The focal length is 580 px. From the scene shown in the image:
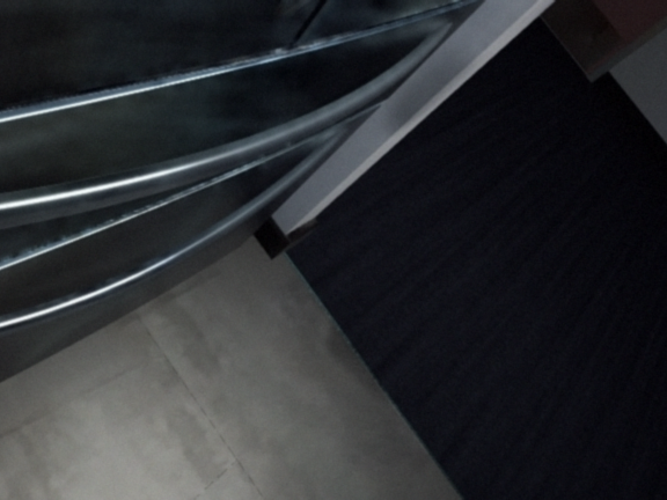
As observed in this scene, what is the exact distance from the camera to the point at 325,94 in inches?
27.65

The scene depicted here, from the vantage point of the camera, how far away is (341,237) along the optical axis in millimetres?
1726

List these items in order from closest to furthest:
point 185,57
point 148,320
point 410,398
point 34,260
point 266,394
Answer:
point 185,57 < point 34,260 < point 148,320 < point 266,394 < point 410,398

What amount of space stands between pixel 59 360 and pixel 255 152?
33.75 inches

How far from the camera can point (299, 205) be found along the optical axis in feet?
4.60

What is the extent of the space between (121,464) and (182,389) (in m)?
0.20

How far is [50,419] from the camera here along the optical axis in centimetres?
107.5

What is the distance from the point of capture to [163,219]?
0.73 meters

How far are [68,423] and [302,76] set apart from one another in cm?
85.6

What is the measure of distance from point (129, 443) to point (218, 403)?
21.3cm

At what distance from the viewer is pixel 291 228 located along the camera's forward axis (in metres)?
1.45

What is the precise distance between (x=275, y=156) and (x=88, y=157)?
38.4 cm

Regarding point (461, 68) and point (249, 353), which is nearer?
point (461, 68)

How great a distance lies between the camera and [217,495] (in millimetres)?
1192

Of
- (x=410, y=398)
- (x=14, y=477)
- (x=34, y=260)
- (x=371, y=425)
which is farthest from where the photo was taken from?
(x=410, y=398)

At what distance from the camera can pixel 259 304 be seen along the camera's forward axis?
1.46 metres

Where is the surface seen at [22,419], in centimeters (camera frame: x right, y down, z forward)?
(-57.6, 31.5, 104.9)

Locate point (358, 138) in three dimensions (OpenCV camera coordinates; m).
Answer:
(0.051, -0.232, 1.219)

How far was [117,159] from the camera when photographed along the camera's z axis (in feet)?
1.59

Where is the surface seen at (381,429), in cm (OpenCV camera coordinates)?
(12.1, 45.9, 150.2)

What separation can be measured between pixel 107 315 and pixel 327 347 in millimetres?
636

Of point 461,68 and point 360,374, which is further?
point 360,374

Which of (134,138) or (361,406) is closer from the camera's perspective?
(134,138)
